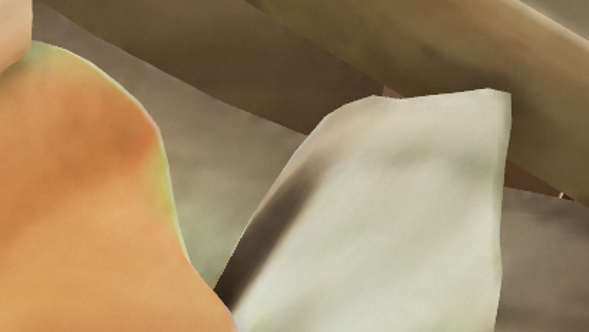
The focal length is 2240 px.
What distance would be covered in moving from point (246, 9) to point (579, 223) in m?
0.413

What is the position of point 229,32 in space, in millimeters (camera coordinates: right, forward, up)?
(-29, 995, 59)

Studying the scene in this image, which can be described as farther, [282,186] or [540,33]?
[282,186]

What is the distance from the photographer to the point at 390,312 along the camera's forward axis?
538 mm

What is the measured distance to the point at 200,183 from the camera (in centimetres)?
61.2

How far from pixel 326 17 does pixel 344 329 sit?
92mm

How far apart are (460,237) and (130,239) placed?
8.0 centimetres

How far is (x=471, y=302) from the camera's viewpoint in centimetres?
53.7

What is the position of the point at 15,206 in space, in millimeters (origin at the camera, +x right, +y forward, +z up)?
(-66, 530, -10)

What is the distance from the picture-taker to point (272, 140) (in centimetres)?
62.6

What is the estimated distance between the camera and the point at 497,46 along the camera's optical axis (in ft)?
1.798

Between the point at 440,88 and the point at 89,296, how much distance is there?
0.391 feet

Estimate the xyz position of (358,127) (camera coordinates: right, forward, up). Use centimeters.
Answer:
(1.6, 56.0, 1.0)

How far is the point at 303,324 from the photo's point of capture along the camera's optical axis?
54.4 cm

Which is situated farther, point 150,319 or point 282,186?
point 282,186

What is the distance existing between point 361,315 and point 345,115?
2.14 inches

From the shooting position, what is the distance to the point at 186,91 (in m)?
0.634

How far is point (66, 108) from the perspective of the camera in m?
0.545

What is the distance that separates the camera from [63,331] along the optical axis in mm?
499
